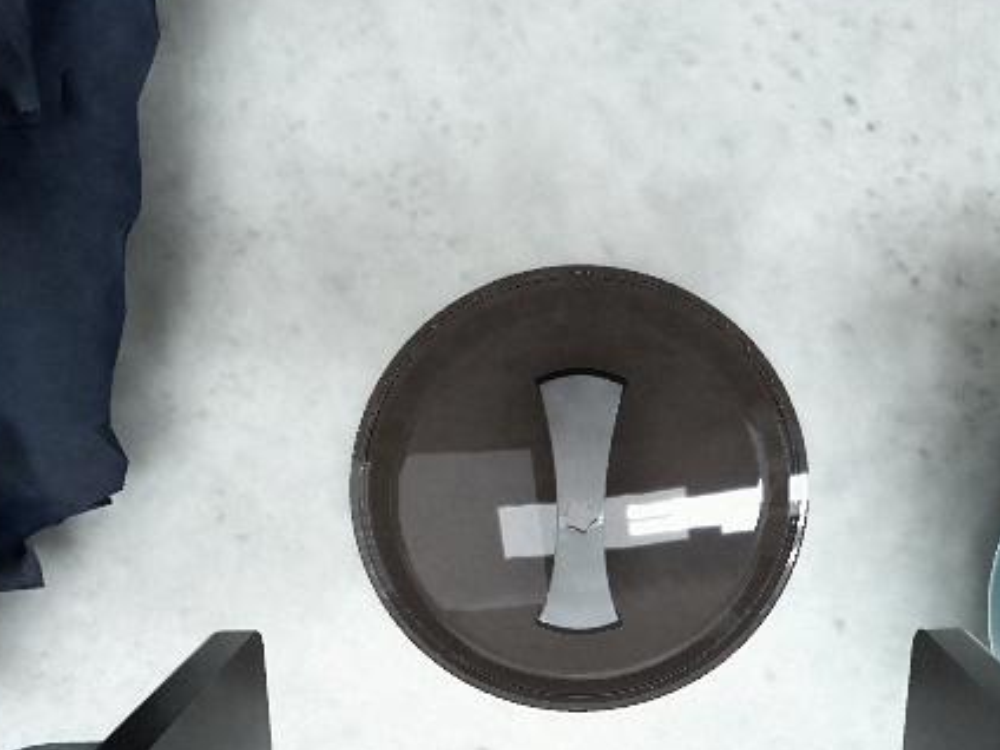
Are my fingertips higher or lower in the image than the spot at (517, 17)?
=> Lower
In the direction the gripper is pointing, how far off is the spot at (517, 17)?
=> 101 millimetres
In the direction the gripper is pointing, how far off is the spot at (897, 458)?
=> 103 millimetres
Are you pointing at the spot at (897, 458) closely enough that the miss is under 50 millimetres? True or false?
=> False
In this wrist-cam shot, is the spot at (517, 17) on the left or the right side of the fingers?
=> Left
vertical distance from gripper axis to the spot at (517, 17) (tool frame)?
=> Up by 112 millimetres
